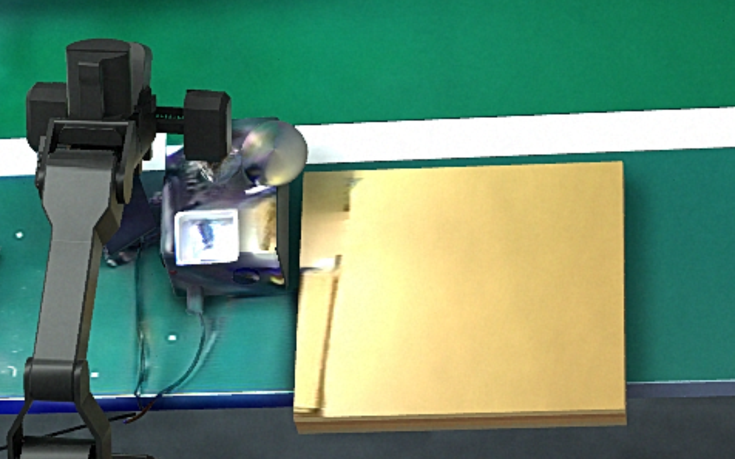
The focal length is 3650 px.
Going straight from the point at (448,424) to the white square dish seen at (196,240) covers 0.30 metres.
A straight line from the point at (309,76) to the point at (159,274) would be 0.27 metres long.
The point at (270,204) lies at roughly 3.54 metres from the camera.
